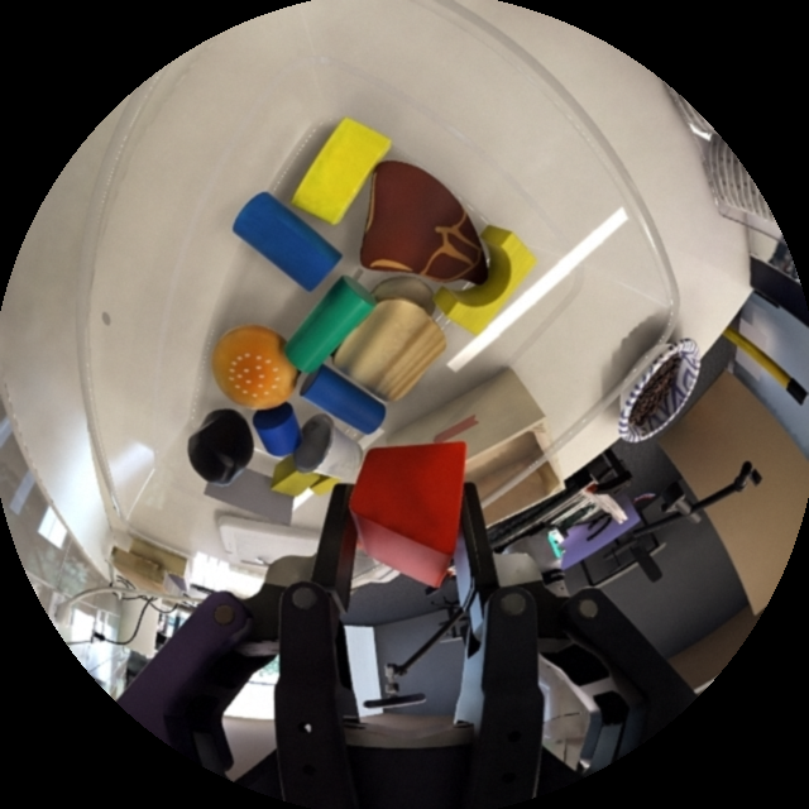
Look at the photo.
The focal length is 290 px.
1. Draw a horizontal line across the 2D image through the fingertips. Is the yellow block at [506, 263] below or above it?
The yellow block at [506, 263] appears above the fingertips in the 2D image.
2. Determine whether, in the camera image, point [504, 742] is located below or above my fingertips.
Point [504, 742] appears below the fingertips in the camera image.
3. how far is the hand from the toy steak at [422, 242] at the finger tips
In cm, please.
Distance from the claw tips to the toy steak at [422, 242] is estimated at 14.0 cm.
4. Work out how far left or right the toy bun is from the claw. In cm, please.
Laterally, the toy bun lies away from the gripper tips by 10.1 cm left.
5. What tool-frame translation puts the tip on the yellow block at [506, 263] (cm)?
The end effector reaches the yellow block at [506, 263] with its fingertips after moving 5.8 cm right, 7.4 cm up and 10.4 cm forward.
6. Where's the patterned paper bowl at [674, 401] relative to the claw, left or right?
With respect to the fingers, the patterned paper bowl at [674, 401] is located on the right.
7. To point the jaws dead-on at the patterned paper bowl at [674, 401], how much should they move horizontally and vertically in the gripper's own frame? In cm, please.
The sideways and vertical offset from the gripper's axis to the patterned paper bowl at [674, 401] is 36.0 cm right and 5.2 cm down.
